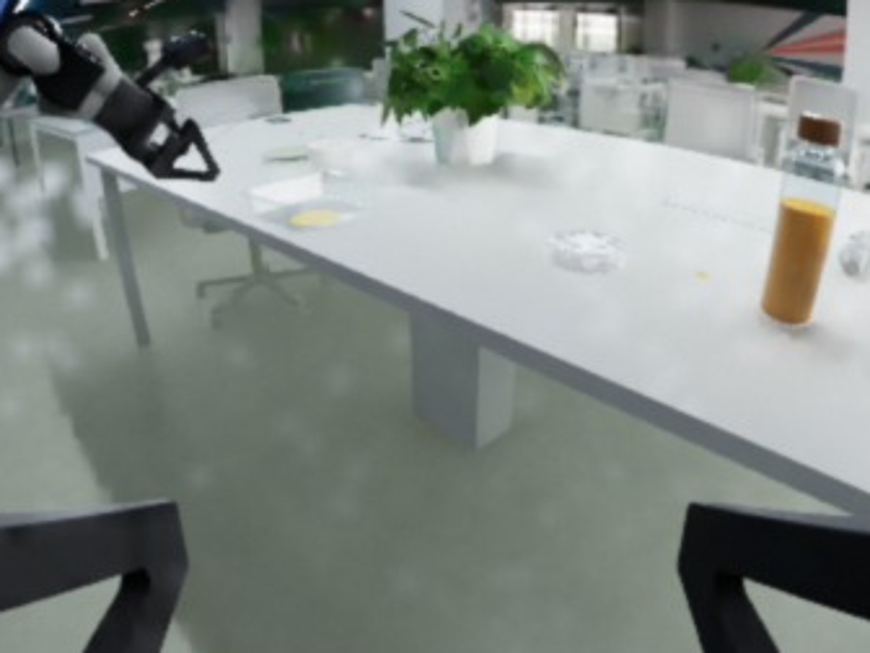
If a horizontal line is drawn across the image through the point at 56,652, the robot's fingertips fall above it.
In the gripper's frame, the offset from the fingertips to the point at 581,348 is 13.1 centimetres to the right, 6.0 centimetres down and 42.3 centimetres forward.
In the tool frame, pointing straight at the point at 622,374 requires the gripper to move down.
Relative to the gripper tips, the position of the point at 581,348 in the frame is higher.
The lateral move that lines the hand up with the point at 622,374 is 15.8 centimetres to the right.
